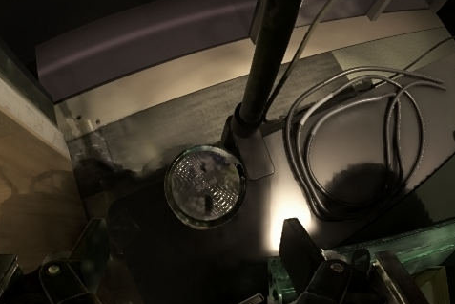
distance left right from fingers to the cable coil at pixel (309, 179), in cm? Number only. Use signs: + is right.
+11.6
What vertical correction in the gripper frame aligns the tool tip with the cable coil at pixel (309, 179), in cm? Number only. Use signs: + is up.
-2.2
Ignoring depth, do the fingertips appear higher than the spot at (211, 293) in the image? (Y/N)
Y.
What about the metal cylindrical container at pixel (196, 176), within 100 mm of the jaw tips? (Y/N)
Y.
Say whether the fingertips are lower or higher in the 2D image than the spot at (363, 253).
Higher.
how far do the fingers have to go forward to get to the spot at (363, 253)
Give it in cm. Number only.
3.8
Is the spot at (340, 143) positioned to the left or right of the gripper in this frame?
right
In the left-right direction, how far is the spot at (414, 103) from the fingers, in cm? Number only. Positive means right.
+29.6
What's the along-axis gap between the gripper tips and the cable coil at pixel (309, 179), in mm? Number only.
113
